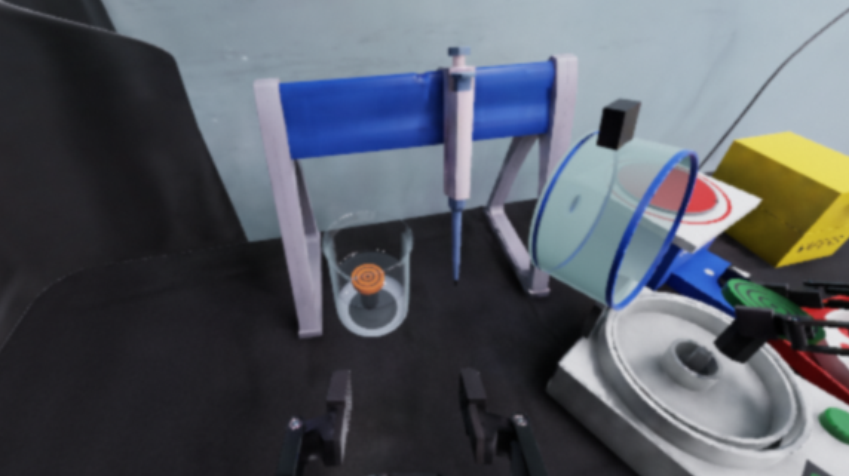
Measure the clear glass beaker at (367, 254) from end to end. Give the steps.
Physical size: about 13.9 cm
Edges: (367, 210), (367, 336)
Apparent size = 336 - 210 = 126 px
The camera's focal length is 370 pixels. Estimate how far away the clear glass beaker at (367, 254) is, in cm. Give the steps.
Depth = focal length * physical size / apparent size = 370 * 13.9 / 126 = 40.8 cm
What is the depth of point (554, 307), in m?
0.45
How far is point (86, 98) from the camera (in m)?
0.42
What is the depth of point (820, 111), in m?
1.08
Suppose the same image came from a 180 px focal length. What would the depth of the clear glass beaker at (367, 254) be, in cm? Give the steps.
Depth = focal length * physical size / apparent size = 180 * 13.9 / 126 = 19.9 cm
